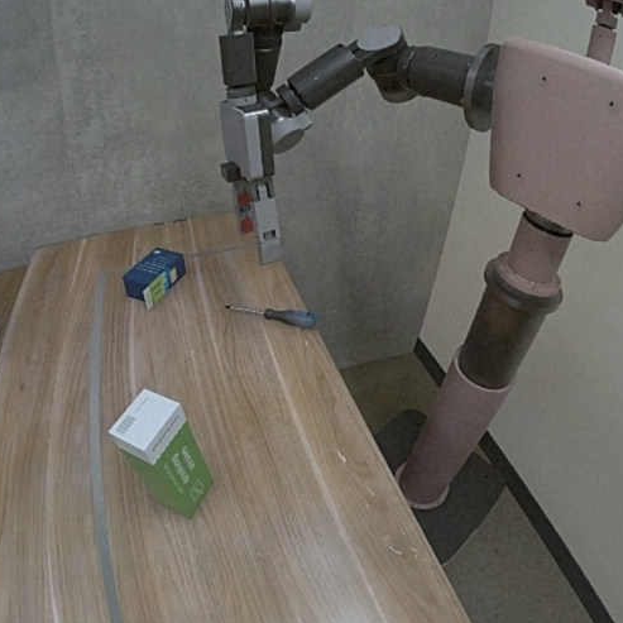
[request] For this image, determine the depth of the screwdriver at column 300, row 321. A rough figure will do. Tell me briefly.
[reply] Roughly 85 cm.
[request] Guess how far the surface at column 91, row 355 is from the lens. A rough figure will do. Answer in a sentence.
[reply] The surface at column 91, row 355 sits about 77 cm away.
[request] Estimate depth: the dark blue box at column 157, row 278. A rough figure will do. Tell me briefly.
[reply] 89 cm or so.
[request] Would you say the surface at column 522, row 537 is behind the surface at column 120, row 163, depth-wise, from the camera's view? Write 1 for yes and 0 for no.
[reply] 1
[request] At what distance from the camera does the surface at column 474, row 603 appear? A rough figure will do. Answer in a sentence.
[reply] It's about 109 cm away.
[request] How far into the scene is the surface at column 187, row 247, counting from the camera? A rough figure will do. Tell me briefly.
[reply] 110 cm from the camera.
